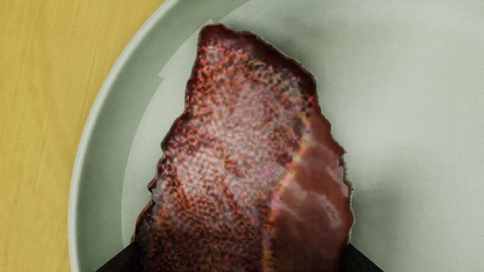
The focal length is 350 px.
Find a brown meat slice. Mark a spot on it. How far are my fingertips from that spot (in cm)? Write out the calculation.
Where the fingertips would meet: at (240, 256), depth ≈ 11.2 cm
Brown meat slice: at (238, 187), depth ≈ 10.2 cm
Forward = object depth - fingertip depth = 10.2 - 11.2 = -1.0 cm
Right of the fingertips ≈ 0.0 cm
Down from the fingertips ≈ -2.4 cm
Straight-line distance = sqrt(forward^2 + right^2 + down^2) = sqrt((-1.0)^2 + 0.0^2 + (-2.4)^2) = 2.6 cm
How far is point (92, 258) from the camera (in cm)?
12.6
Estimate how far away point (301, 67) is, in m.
0.098
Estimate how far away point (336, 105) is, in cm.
13.2
